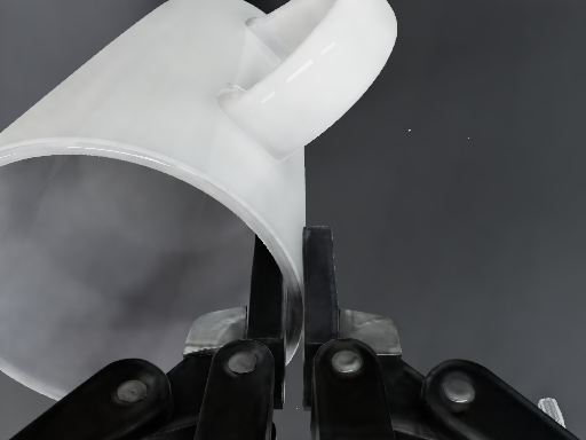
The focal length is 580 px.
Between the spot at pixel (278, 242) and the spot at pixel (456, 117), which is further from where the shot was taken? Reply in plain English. the spot at pixel (456, 117)
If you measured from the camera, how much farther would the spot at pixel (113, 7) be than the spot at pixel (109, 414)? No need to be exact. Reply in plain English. Approximately 13 cm.
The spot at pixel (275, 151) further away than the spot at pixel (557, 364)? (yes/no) No.
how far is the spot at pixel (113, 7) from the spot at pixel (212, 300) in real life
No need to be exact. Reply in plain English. The distance is about 12 cm.
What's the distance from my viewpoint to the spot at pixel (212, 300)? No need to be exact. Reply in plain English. Roughly 18 cm from the viewpoint.
